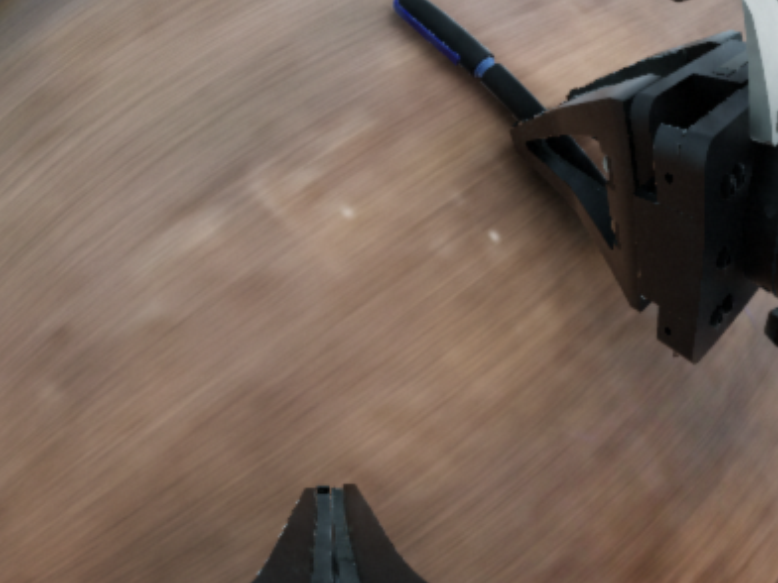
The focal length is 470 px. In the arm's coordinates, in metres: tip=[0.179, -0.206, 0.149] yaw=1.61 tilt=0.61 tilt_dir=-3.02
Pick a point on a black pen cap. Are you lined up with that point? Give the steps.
Black pen cap: pixel (453, 44)
Where the gripper would land if lowered straight down: (338, 474)
Gap right in the picture ~ 0.052 m
Gap up in the picture ~ 0.167 m
Picture right, in the arm's axes = (cos(yaw), sin(yaw)) = (cos(1.61), sin(1.61)) = (-0.039, 0.999)
Picture up, in the arm's axes = (-sin(yaw), cos(yaw)) = (-0.999, -0.039)
Move = gap right * picture right + gap up * picture up = 0.052 * (-0.039, 0.999) + 0.167 * (-0.999, -0.039) = (-0.169, 0.045) m
Goal = tip + move = (0.179, -0.206) + (-0.169, 0.045) = (0.010, -0.161) m
Length of the move = sqrt((-0.169)**2 + 0.045**2) = 0.175 m
Lined up (within 0.02 m)? 0.175 >= 0.02, so no
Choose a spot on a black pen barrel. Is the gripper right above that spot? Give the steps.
Black pen barrel: pixel (503, 82)
Where the gripper would land if lowered straight down: (338, 474)
Gap right in the picture ~ 0.069 m
Gap up in the picture ~ 0.146 m
Picture right, in the arm's axes = (cos(yaw), sin(yaw)) = (cos(1.61), sin(1.61)) = (-0.039, 0.999)
Picture up, in the arm's axes = (-sin(yaw), cos(yaw)) = (-0.999, -0.039)
Move = gap right * picture right + gap up * picture up = 0.069 * (-0.039, 0.999) + 0.146 * (-0.999, -0.039) = (-0.149, 0.063) m
Goal = tip + move = (0.179, -0.206) + (-0.149, 0.063) = (0.030, -0.143) m
Length of the move = sqrt((-0.149)**2 + 0.063**2) = 0.162 m
Lined up (within 0.02 m)? 0.162 >= 0.02, so no
